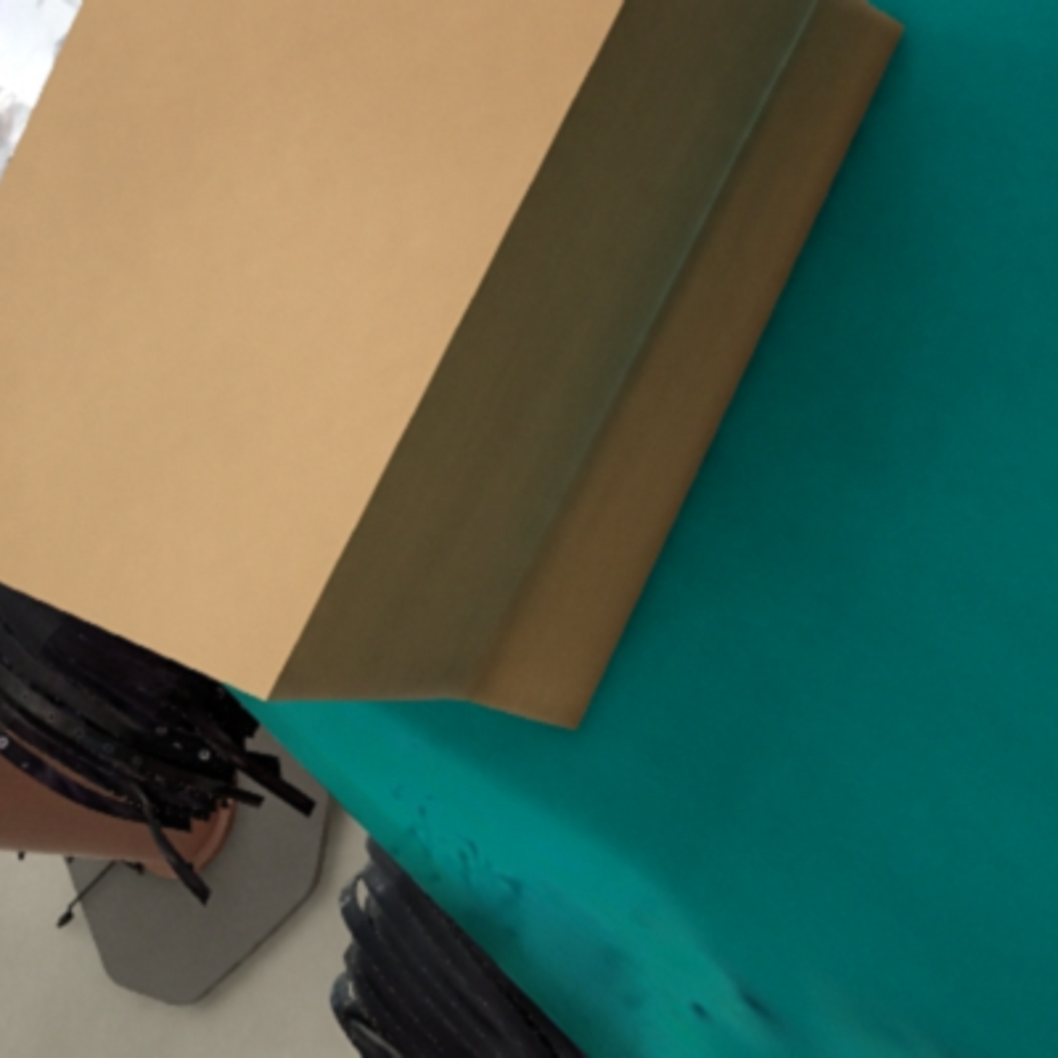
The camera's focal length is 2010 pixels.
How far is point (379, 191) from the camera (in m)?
1.082
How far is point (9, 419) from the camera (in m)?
1.270
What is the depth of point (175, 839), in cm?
253.7
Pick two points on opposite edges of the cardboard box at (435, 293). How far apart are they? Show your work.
Actual span ≈ 49.4 cm
Endpoints: (31, 109), (719, 422)
Span in the image = √((719 − 31)² + (422 − 109)²) = 756 px
